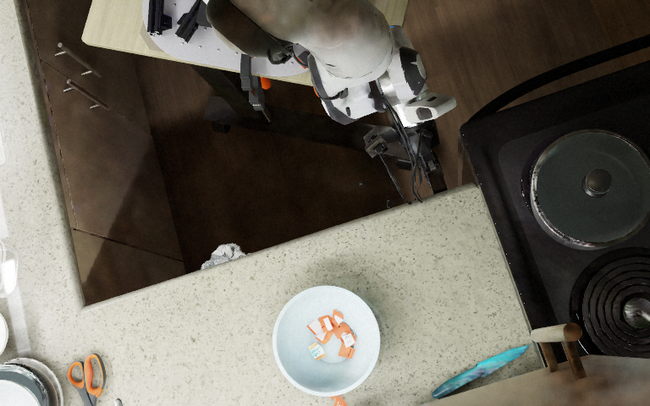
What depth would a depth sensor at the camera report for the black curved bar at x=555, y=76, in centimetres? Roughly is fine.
138
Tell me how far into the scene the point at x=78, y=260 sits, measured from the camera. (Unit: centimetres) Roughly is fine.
155
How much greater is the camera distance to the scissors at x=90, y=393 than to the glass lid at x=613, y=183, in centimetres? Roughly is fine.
23
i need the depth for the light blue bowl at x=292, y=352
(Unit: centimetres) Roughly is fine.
131
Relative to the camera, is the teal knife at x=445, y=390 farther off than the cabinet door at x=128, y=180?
no
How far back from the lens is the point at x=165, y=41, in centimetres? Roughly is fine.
155
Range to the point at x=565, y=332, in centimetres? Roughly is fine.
48
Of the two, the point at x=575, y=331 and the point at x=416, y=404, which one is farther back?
point at x=416, y=404
